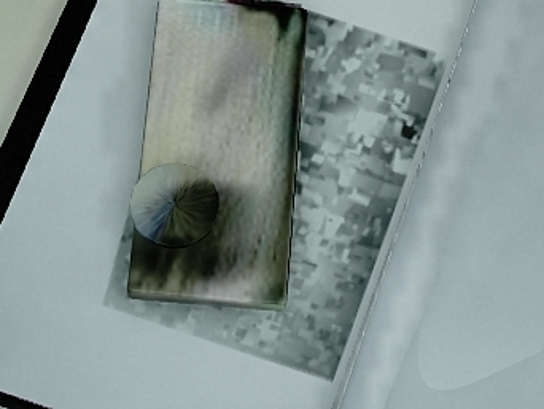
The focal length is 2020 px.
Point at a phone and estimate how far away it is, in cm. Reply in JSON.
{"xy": [220, 51], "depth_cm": 102.1}
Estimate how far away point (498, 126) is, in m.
1.015
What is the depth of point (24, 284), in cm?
97.9
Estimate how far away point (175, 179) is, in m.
0.988
